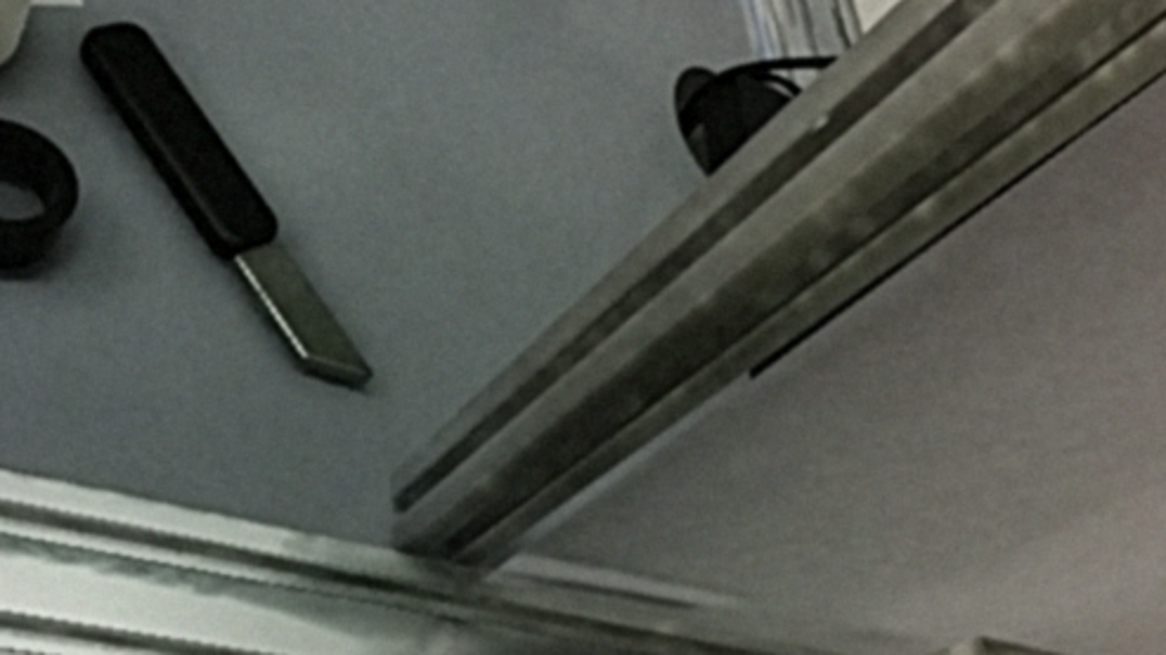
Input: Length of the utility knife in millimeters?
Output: close to 150 mm
